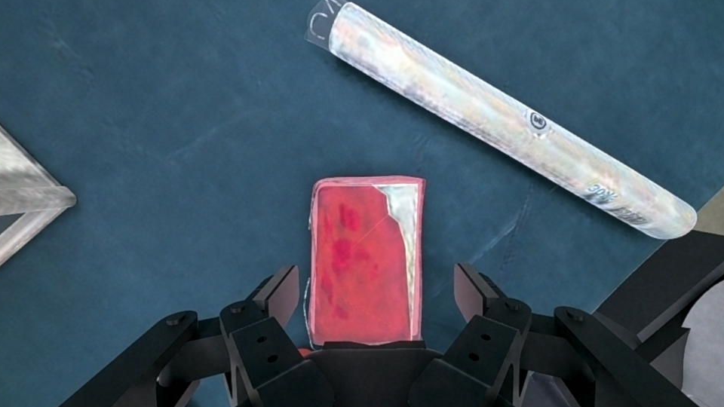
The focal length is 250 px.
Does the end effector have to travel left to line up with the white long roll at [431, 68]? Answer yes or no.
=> No.
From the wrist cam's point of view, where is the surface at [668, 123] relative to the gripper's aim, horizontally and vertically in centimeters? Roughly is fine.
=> right 26, then up 10
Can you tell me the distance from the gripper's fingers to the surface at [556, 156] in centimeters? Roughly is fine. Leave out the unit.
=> 15
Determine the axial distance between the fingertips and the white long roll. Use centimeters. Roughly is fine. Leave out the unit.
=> 3
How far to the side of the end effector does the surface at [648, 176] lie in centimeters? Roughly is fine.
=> right 24
